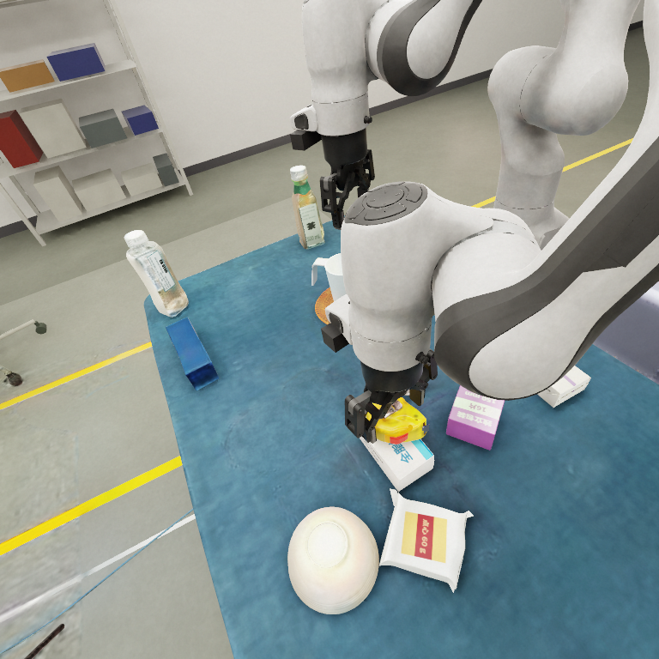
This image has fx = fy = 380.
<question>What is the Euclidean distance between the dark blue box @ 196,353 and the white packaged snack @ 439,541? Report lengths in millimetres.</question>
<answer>approx. 510 millimetres</answer>
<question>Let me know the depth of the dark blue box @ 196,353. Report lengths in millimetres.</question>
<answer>approx. 713 millimetres</answer>
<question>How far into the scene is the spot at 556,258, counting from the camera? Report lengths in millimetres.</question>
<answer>approx. 222 millimetres</answer>
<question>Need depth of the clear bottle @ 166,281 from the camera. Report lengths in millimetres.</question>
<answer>approx. 826 millimetres</answer>
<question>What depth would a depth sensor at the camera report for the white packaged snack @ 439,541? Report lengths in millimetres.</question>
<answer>approx. 456 millimetres</answer>
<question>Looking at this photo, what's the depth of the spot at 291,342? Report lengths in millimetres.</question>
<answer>approx. 772 millimetres</answer>
